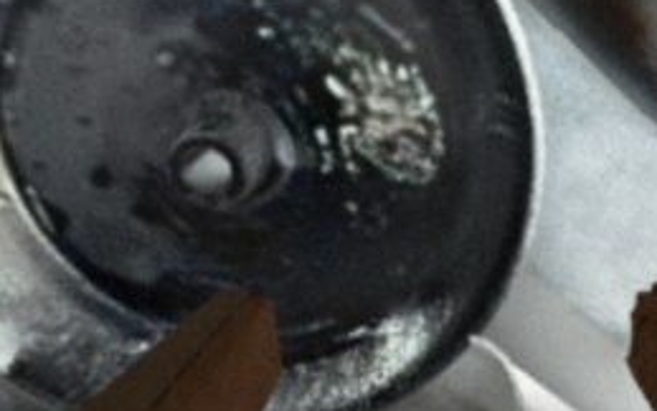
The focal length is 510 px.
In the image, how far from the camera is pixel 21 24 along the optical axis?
17.4 centimetres

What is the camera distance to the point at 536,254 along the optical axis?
0.176 meters

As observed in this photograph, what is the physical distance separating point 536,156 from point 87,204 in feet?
0.475

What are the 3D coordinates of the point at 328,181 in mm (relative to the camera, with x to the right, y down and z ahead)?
(2, -8, 173)

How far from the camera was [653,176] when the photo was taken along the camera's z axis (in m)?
0.154

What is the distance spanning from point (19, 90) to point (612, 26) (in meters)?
0.180

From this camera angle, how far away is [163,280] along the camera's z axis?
0.195 metres

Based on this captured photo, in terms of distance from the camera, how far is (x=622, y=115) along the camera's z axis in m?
0.151

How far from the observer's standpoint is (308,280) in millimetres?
186

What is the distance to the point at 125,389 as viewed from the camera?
5.3 centimetres

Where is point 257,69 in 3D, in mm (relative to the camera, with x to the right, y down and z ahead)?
(-19, -41, 166)

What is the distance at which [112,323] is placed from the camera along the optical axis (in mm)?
203

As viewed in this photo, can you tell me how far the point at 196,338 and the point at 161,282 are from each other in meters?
0.142

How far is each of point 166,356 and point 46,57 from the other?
5.75 inches

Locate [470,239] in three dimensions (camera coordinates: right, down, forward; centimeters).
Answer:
(4.9, 1.2, 16.9)

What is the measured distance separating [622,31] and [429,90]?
61 millimetres

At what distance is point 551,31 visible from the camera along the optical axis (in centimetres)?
14.9
